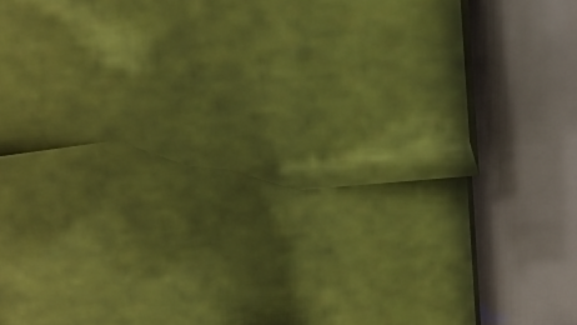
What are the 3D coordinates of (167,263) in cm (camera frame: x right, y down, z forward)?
(-1.8, 1.5, 16.5)

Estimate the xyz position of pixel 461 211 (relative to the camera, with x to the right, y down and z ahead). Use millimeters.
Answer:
(26, 7, 165)

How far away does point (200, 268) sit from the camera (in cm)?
16.5

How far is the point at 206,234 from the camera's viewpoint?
163 millimetres

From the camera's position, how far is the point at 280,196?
16.1 cm

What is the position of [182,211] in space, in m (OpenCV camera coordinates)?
(-0.015, 0.007, 0.161)

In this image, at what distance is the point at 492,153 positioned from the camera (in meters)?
0.17

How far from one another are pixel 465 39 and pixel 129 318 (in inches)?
2.58

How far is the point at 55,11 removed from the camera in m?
0.15

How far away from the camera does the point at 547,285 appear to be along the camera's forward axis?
0.17 m

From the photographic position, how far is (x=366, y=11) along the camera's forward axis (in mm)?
148

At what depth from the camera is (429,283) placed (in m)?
0.17

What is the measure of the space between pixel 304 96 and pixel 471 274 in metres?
0.04

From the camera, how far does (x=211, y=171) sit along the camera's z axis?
0.16 meters
